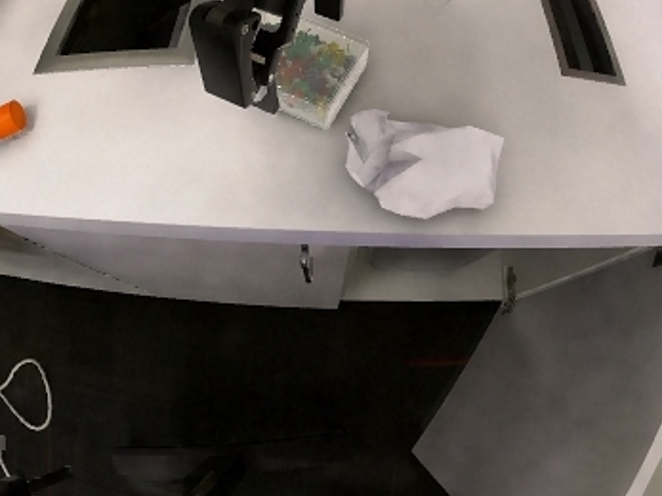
Camera-to-point at column 220, row 117 range in centimeters?
=> That's 30.4 cm.
Camera-to-open cabinet door seen at column 556, row 395 range in centimeters?
=> That's 51.6 cm.
Camera-to-crumpled white paper seen at column 464, row 174 range in centimeters?
=> That's 26.3 cm.
Camera-to-point at column 437, row 317 range in centimeters?
=> That's 112.7 cm.
Camera-to-point at column 178, row 418 range in centimeters?
=> That's 106.0 cm.
Camera-to-point at column 598, row 84 range in centimeters?
=> That's 31.6 cm.
what is distance of the point at column 54, row 344 to the camera
Use centimeters.
=> Close to 109.5 cm.
